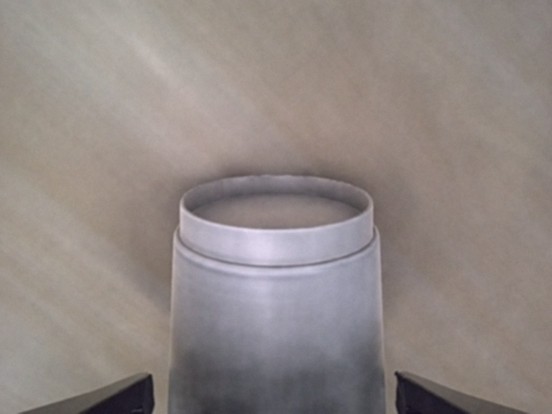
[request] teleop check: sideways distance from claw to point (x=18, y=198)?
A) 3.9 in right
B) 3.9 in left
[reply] B)
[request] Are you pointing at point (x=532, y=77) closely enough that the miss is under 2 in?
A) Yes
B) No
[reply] B)
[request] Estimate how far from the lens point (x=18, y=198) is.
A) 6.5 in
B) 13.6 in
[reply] A)
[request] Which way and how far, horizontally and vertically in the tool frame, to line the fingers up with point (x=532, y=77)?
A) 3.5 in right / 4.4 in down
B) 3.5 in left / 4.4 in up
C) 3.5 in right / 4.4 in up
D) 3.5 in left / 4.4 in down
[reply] C)
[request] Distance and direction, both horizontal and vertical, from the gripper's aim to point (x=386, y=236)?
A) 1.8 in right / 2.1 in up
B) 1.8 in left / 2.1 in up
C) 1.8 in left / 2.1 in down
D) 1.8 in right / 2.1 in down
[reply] A)
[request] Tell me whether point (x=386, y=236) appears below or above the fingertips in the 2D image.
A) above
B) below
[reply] A)
